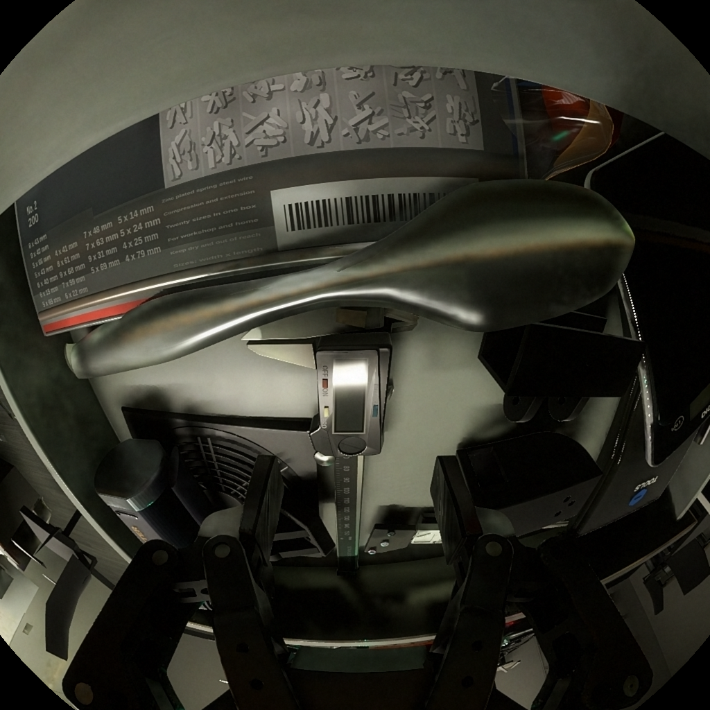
Q1. depth of the surface at x=356, y=199
Give it in inches. No need to be exact. Write numbers in words.
A1. Three inches

Q2. depth of the digital caliper seen at x=356, y=406
Give it in inches. No need to be exact. Write numbers in words.
A2. Five inches

Q3. depth of the surface at x=617, y=355
Give it in inches. No need to be exact. Write numbers in words.
A3. Four inches

Q4. depth of the surface at x=163, y=430
Give it in inches. No need to be exact. Write numbers in words.
A4. Six inches

